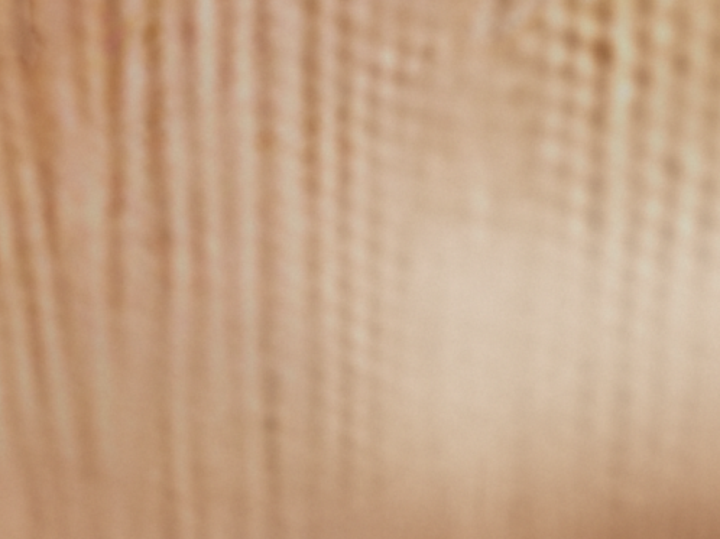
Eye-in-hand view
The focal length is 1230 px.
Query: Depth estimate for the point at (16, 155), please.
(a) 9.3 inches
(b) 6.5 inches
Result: b
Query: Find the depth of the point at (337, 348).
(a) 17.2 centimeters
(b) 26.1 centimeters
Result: a
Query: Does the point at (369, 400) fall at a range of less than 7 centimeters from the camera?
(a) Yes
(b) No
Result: b
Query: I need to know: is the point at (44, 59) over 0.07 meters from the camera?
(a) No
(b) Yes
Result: b
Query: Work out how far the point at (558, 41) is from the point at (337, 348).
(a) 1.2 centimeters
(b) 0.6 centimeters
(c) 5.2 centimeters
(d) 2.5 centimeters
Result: c
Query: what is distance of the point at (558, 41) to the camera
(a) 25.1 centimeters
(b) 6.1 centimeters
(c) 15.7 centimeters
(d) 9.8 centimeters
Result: c
